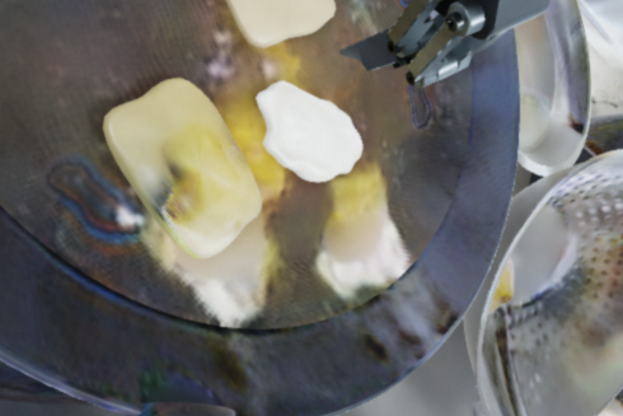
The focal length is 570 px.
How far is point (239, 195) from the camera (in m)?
0.258
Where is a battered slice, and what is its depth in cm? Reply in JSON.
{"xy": [303, 129], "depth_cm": 29.5}
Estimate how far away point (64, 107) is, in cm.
21.5
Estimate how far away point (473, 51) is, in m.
0.201
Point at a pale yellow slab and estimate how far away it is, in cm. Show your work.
Location: (195, 162)
Edges: (143, 95), (228, 244)
Apparent size = sqrt((228 - 143)^2 + (244 - 95)^2) = 172 px
Real size: about 7.3 cm
Depth = focal length * real size / apparent size = 570 * 7.3 / 172 = 24.2 cm
